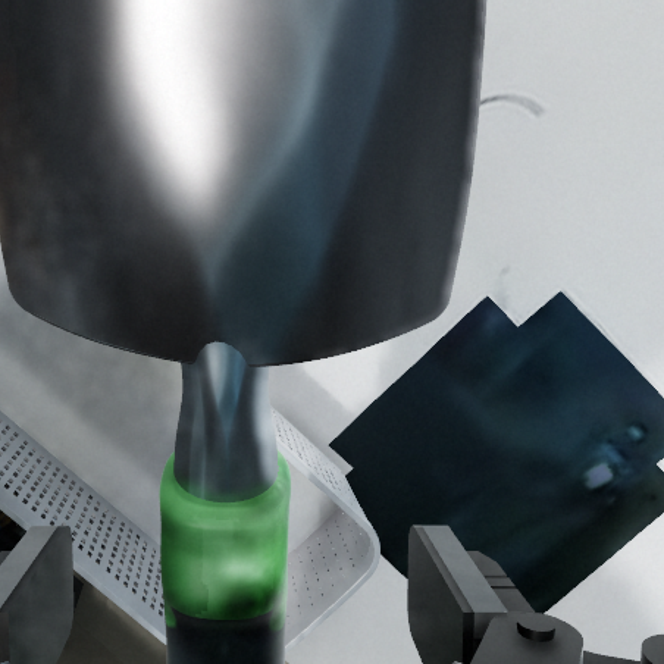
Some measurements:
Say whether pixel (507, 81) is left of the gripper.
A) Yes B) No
B

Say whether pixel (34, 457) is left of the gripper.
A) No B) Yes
B

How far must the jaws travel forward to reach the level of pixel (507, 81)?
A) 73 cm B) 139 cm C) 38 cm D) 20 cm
D

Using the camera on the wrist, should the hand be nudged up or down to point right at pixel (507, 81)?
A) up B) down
A

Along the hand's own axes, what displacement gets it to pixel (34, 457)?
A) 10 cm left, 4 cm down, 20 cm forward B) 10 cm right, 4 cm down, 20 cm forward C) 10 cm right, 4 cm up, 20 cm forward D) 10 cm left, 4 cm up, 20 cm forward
A

